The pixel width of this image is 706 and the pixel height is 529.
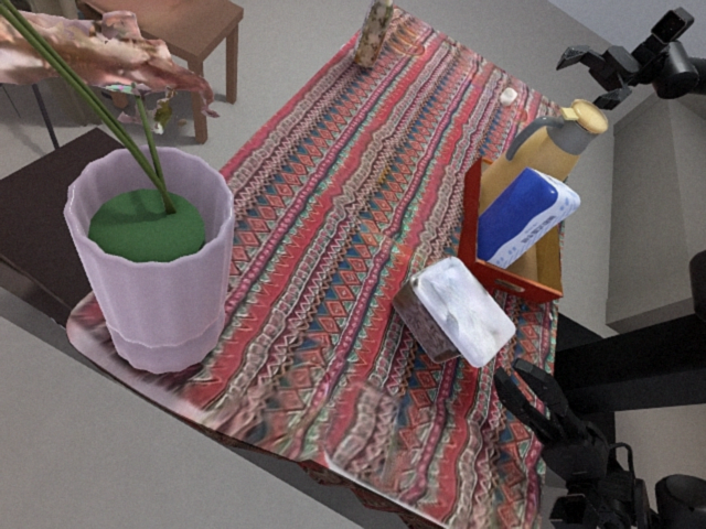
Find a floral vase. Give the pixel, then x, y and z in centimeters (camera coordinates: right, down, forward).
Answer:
(376, 20), at (6.0, -61.4, 87.8)

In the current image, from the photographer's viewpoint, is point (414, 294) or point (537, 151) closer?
point (414, 294)

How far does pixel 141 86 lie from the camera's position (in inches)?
13.81

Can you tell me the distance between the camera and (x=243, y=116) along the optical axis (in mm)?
1743

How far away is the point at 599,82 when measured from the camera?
0.80 metres

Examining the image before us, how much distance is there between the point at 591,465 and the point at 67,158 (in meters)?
1.26

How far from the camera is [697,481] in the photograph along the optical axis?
19.02 inches

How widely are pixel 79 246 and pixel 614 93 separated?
963 millimetres

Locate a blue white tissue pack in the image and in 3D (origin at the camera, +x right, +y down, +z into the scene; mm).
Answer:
[543,206], at (322, -98, 592)

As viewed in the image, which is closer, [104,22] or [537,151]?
[104,22]

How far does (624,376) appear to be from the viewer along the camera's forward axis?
0.95 m

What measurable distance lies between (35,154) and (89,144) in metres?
0.66

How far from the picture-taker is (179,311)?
1.205 feet

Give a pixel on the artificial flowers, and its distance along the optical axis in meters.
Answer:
(131, 69), 0.358 meters

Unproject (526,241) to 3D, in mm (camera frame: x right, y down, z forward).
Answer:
(331, -43, 665)

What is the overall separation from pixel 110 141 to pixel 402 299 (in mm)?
897

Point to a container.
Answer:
(405, 294)

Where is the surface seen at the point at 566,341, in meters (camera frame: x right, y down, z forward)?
(0.814, 0.292, 1.332)

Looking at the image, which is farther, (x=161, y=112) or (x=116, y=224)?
(x=161, y=112)

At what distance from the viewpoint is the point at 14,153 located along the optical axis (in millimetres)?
1304

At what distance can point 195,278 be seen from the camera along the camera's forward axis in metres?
0.34
